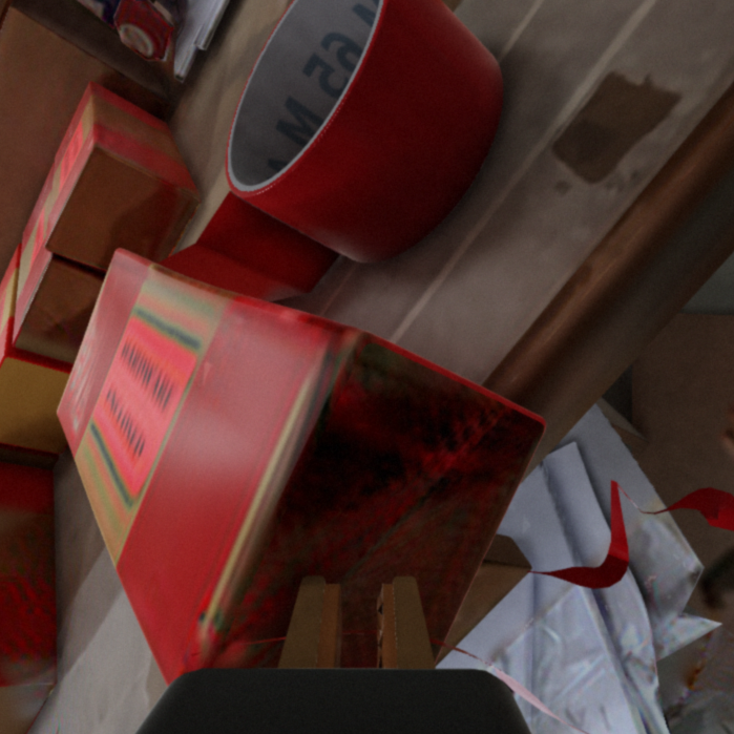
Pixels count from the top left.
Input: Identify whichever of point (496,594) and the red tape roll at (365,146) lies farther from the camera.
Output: point (496,594)
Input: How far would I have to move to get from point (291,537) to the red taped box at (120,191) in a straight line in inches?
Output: 12.9 inches
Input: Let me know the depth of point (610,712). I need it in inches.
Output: 15.5 inches
